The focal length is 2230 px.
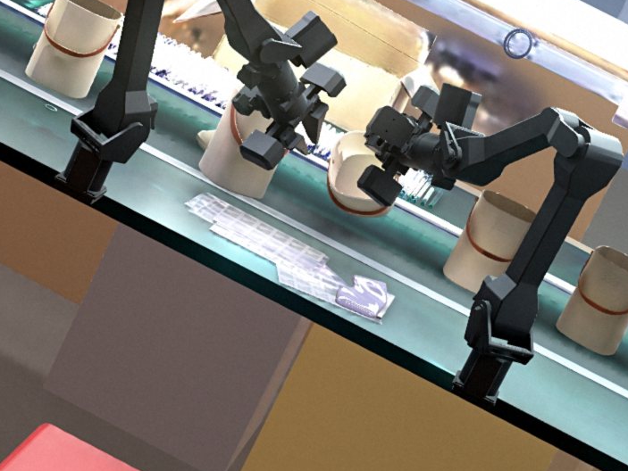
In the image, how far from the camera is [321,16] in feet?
14.522

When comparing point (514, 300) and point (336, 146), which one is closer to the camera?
point (514, 300)

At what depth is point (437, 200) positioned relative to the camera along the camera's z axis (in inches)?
156.61

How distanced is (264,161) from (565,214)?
0.488 m

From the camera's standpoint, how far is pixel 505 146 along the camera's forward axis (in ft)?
10.202

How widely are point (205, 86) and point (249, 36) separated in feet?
2.814

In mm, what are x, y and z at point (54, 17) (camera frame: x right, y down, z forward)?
(-408, -344, 3509)

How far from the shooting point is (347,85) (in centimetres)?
417.0

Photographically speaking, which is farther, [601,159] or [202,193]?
[202,193]

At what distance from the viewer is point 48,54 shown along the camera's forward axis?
11.541 feet

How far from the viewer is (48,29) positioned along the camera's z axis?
351.7 centimetres

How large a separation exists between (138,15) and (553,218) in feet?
2.043

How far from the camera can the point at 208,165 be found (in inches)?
136.40

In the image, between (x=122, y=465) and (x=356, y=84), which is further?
(x=356, y=84)

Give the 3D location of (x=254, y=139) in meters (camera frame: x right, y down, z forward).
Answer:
(-0.088, -0.141, 3.277)

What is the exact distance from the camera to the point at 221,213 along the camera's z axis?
331.2 cm

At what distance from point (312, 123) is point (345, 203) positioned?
0.579 feet
